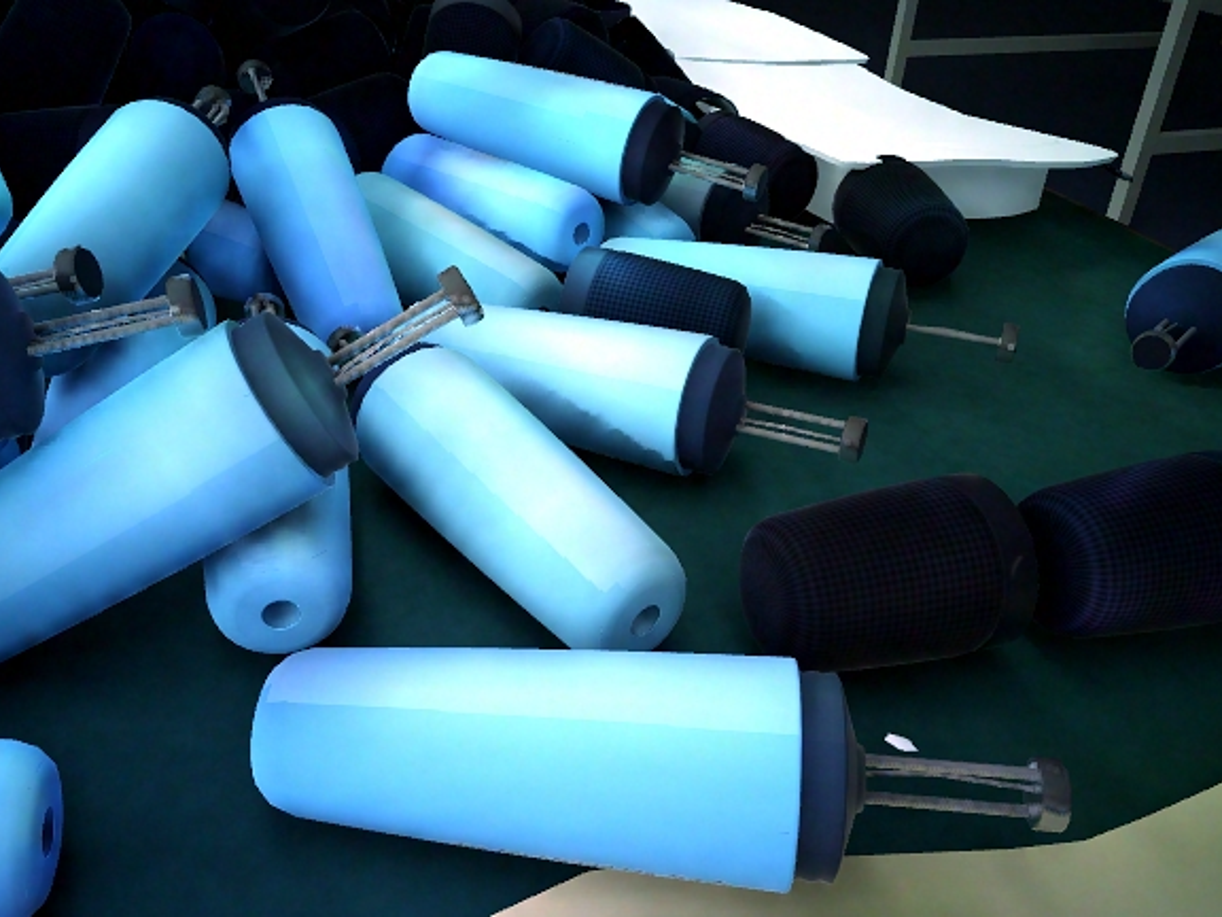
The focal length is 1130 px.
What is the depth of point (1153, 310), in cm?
34.2
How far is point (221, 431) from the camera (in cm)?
19.2
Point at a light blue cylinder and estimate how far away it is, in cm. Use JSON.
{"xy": [631, 378], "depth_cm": 27.3}
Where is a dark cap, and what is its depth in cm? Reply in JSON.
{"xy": [1123, 565], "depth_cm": 21.7}
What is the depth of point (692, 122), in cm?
44.8
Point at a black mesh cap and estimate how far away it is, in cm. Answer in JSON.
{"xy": [904, 548], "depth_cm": 21.0}
